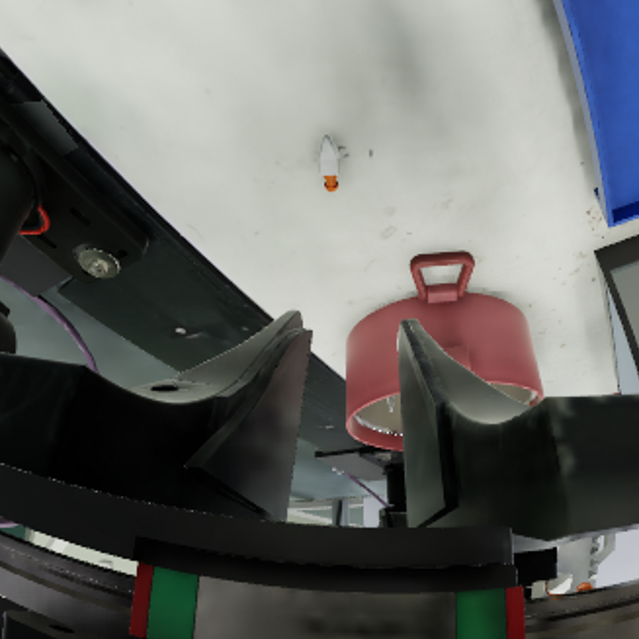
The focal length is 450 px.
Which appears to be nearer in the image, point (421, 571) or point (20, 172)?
point (421, 571)

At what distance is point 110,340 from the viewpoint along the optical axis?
0.38 metres

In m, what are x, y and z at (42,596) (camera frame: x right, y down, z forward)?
(-0.028, 0.027, 0.033)

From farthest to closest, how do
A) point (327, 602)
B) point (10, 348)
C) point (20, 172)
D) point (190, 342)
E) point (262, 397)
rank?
point (190, 342)
point (20, 172)
point (10, 348)
point (262, 397)
point (327, 602)

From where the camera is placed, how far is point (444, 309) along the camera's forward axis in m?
0.28

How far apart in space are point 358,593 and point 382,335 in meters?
0.27

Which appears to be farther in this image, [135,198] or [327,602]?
[135,198]

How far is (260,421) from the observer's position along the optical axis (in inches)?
3.58

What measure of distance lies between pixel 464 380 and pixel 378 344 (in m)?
0.20

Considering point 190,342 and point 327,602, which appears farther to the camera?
point 190,342

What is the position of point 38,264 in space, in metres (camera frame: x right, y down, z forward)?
(-0.196, -0.034, 0.271)

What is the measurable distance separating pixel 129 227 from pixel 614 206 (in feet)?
0.87

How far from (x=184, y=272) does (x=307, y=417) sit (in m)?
0.26

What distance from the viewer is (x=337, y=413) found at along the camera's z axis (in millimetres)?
487

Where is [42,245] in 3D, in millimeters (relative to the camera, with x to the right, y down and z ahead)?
(-176, -43, 247)

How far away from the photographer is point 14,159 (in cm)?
17.8

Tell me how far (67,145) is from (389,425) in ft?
1.02

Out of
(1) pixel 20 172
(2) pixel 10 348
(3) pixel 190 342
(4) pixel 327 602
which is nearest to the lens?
(4) pixel 327 602

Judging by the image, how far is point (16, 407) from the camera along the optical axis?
38 millimetres

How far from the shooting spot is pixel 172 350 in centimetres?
37.7

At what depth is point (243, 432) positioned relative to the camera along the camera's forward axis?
0.08 m

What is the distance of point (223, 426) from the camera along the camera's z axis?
7.5 cm

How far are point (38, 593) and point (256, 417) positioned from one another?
0.188 ft
